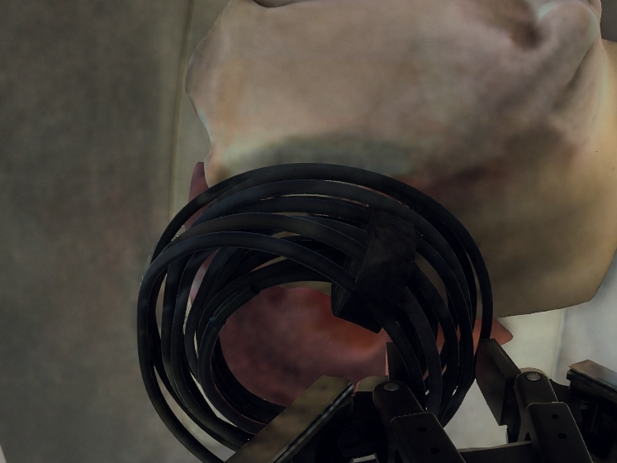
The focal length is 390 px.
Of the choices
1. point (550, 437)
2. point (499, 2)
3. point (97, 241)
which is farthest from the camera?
point (97, 241)

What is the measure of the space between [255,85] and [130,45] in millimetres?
93

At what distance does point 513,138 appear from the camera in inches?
5.45

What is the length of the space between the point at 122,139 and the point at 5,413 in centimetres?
14.5

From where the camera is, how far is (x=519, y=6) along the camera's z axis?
121mm

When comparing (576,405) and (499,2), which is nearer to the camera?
(576,405)

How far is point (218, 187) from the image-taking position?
144 millimetres

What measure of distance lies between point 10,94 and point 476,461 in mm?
190

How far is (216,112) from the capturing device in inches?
6.32

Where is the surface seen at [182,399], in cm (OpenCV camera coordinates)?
(-6.3, 8.0, 17.2)

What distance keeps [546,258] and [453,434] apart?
14.7cm

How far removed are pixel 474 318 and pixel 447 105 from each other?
9.0 centimetres

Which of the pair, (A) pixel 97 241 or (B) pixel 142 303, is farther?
(A) pixel 97 241

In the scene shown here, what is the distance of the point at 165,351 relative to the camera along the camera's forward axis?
0.160 m

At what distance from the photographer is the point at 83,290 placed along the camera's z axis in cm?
16.6

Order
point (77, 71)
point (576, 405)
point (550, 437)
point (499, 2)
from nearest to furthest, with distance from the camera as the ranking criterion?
point (550, 437) < point (576, 405) < point (499, 2) < point (77, 71)

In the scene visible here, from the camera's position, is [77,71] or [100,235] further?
[100,235]

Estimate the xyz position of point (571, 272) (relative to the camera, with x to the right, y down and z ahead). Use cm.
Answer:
(13.7, 2.1, 17.2)

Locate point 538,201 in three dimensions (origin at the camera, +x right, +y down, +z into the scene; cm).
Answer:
(10.3, -1.5, 15.6)

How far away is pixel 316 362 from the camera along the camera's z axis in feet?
0.707

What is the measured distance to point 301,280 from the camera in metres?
0.145

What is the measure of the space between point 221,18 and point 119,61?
2.59 inches

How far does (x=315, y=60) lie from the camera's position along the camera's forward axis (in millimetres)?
150
